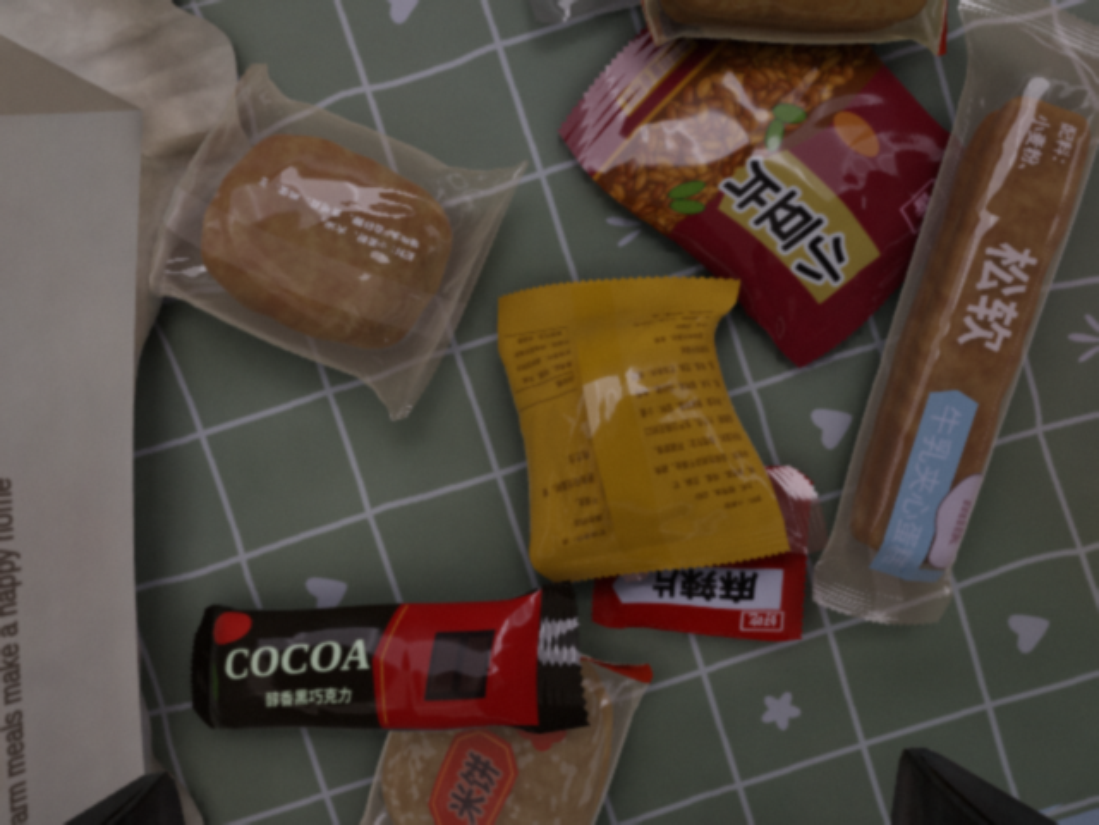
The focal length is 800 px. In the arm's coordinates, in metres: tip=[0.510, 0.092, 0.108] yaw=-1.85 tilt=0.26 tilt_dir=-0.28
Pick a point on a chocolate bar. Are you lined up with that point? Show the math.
Chocolate bar: pixel (521, 635)
Where the gripper would land: (537, 520)
Gap right in the image ~ -0.007 m
Gap up in the image ~ -0.036 m
Image right, in the arm's axes = (cos(yaw), sin(yaw)) = (cos(-1.85), sin(-1.85)) = (-0.276, -0.961)
Image up, in the arm's axes = (-sin(yaw), cos(yaw)) = (0.961, -0.276)
Move = gap right * image right + gap up * image up = -0.007 * (-0.276, -0.961) + (-0.036) * (0.961, -0.276) = (-0.033, 0.017) m
Target = tip + move = (0.510, 0.092) + (-0.033, 0.017) = (0.477, 0.109) m
Length of the move = sqrt((-0.033)**2 + 0.017**2) = 0.037 m
Lined up (within 0.02 m)? 0.037 >= 0.02, so no
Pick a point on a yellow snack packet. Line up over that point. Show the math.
Yellow snack packet: pixel (619, 348)
Where the gripper would land: (537, 520)
Gap right in the image ~ 0.028 m
Gap up in the image ~ 0.056 m
Image right, in the arm's axes = (cos(yaw), sin(yaw)) = (cos(-1.85), sin(-1.85)) = (-0.276, -0.961)
Image up, in the arm's axes = (-sin(yaw), cos(yaw)) = (0.961, -0.276)
Move = gap right * image right + gap up * image up = 0.028 * (-0.276, -0.961) + 0.056 * (0.961, -0.276) = (0.046, -0.042) m
Target = tip + move = (0.510, 0.092) + (0.046, -0.042) = (0.556, 0.050) m
Length of the move = sqrt(0.046**2 + (-0.042)**2) = 0.062 m
Lined up already (within 0.02 m)? 0.062 >= 0.02, so no
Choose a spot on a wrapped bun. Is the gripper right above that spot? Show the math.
Wrapped bun: pixel (368, 239)
Where the gripper would land: (537, 520)
Gap right in the image ~ -0.049 m
Gap up in the image ~ 0.092 m
Image right, in the arm's axes = (cos(yaw), sin(yaw)) = (cos(-1.85), sin(-1.85)) = (-0.276, -0.961)
Image up, in the arm's axes = (-sin(yaw), cos(yaw)) = (0.961, -0.276)
Move = gap right * image right + gap up * image up = -0.049 * (-0.276, -0.961) + 0.092 * (0.961, -0.276) = (0.102, 0.022) m
Target = tip + move = (0.510, 0.092) + (0.102, 0.022) = (0.612, 0.114) m
Length of the move = sqrt(0.102**2 + 0.022**2) = 0.104 m
Lined up (within 0.02 m)? 0.104 >= 0.02, so no
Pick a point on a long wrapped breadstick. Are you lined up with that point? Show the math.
Long wrapped breadstick: pixel (912, 543)
Where the gripper would land: (537, 520)
Gap right in the image ~ 0.122 m
Gap up in the image ~ -0.011 m
Image right, in the arm's axes = (cos(yaw), sin(yaw)) = (cos(-1.85), sin(-1.85)) = (-0.276, -0.961)
Image up, in the arm's axes = (-sin(yaw), cos(yaw)) = (0.961, -0.276)
Move = gap right * image right + gap up * image up = 0.122 * (-0.276, -0.961) + (-0.011) * (0.961, -0.276) = (-0.044, -0.114) m
Target = tip + move = (0.510, 0.092) + (-0.044, -0.114) = (0.466, -0.022) m
Length of the move = sqrt((-0.044)**2 + (-0.114)**2) = 0.122 m
Lined up (within 0.02 m)? 0.122 >= 0.02, so no
